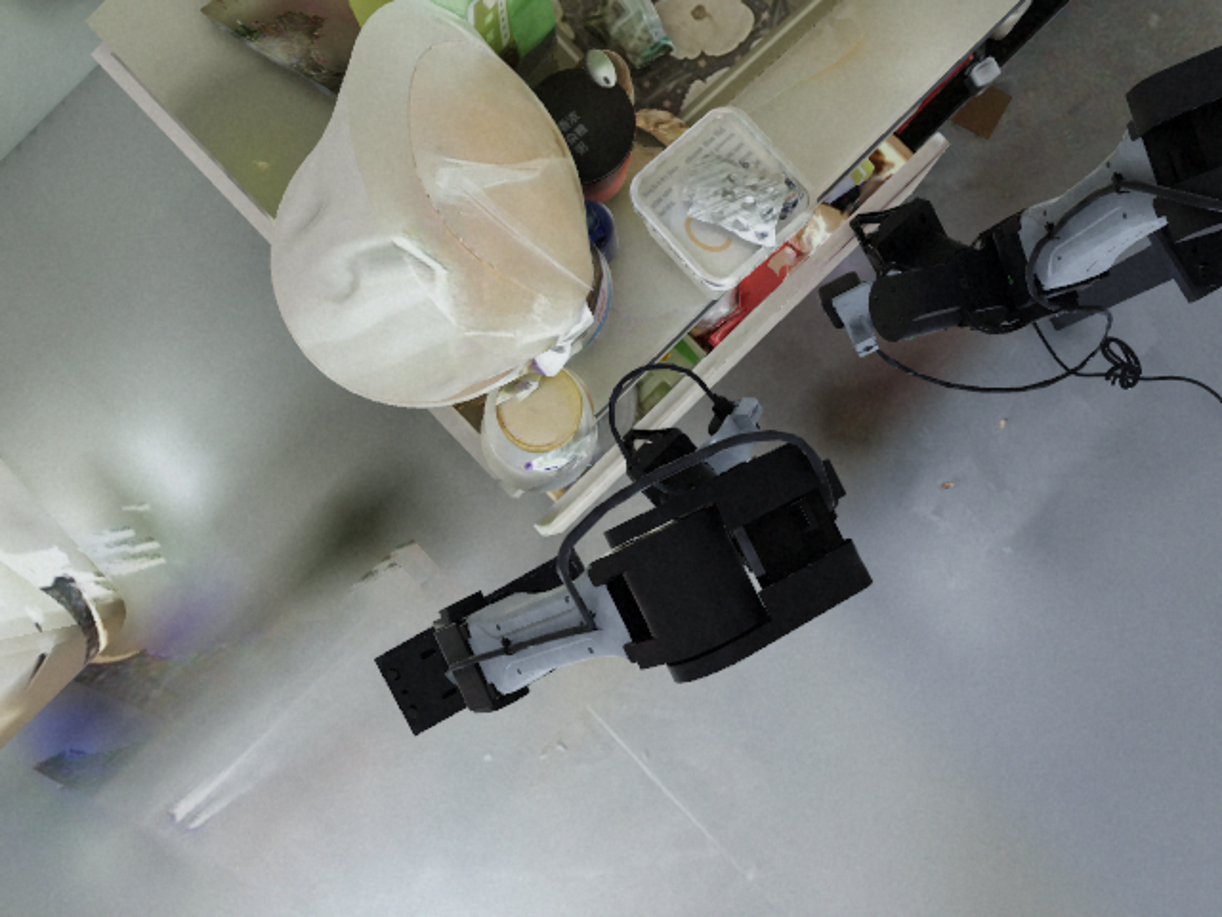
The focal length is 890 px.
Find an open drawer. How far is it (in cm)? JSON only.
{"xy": [877, 195], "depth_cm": 92.7}
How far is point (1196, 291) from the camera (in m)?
0.787
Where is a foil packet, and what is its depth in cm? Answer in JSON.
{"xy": [753, 220], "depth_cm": 70.5}
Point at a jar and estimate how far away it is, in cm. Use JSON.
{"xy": [543, 426], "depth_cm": 69.0}
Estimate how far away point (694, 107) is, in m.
0.826
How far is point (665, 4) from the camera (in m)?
0.833
